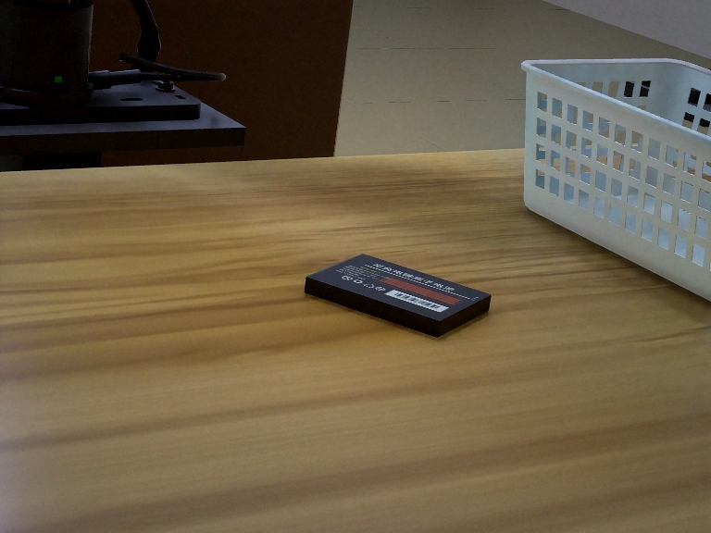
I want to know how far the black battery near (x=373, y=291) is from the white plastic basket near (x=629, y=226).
About 229 mm.
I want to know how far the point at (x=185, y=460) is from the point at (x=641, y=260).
About 353 mm.
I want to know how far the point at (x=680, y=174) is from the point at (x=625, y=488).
About 255 mm.
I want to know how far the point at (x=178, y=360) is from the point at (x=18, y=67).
About 359 mm.
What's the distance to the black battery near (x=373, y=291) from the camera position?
About 756 mm.
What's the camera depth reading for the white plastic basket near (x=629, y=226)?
I'd estimate 929 mm.
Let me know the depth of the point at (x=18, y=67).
Close to 972 mm.
